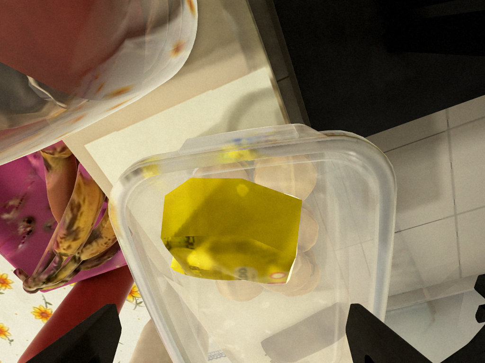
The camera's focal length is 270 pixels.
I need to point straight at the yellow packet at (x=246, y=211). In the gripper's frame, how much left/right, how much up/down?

Move the gripper 0.5 cm right and 2.9 cm up.

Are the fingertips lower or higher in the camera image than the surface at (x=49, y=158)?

In the camera image, the fingertips appear lower than the surface at (x=49, y=158).

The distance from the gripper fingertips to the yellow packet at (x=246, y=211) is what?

I'd put it at 3.9 cm.

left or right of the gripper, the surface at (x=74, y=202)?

Left.

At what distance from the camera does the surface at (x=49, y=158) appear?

Its depth is about 33.2 cm.

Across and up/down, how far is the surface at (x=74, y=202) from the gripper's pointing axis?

In the end effector's frame, pointing the fingers straight at the surface at (x=74, y=202) calls for a shift of 18.3 cm left and 5.7 cm down.

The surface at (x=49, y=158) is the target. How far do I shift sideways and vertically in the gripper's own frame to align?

In the gripper's own frame, pointing the fingers straight at the surface at (x=49, y=158) calls for a shift of 23.4 cm left and 2.2 cm down.

